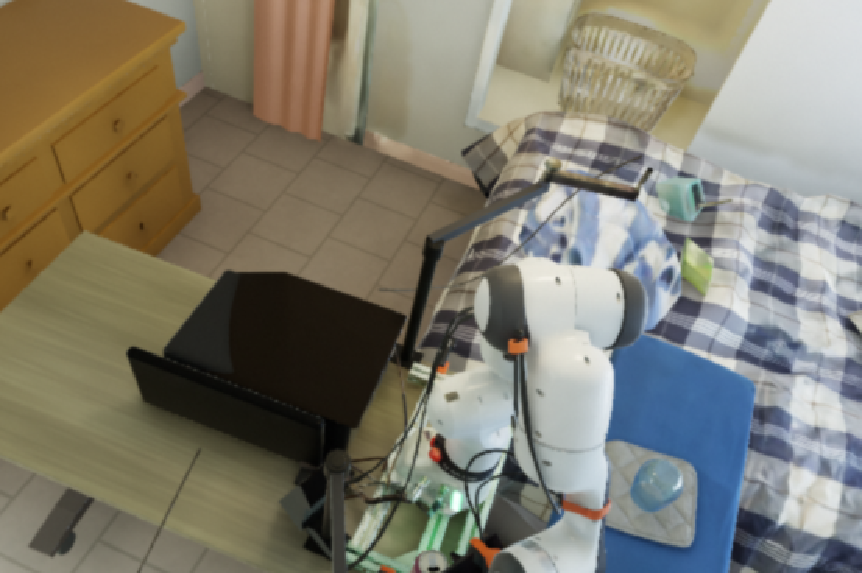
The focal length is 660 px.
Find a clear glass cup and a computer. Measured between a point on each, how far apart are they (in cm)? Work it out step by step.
Clear glass cup: at (657, 486), depth: about 128.2 cm
Computer: at (307, 376), depth: about 133.7 cm
Offset across the image: about 71.8 cm
Depth offset = 133.7 - 128.2 = 5.5 cm
Total distance = sqrt(offset across the image^2 + depth offset^2) = sqrt(71.8^2 + 5.5^2) = 72.0 cm
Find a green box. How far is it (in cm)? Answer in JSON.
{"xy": [697, 273], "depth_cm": 195.5}
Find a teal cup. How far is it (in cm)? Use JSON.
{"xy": [675, 200], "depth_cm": 220.1}
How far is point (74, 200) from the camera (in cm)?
216.3
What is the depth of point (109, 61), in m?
2.087
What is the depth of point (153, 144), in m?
2.444
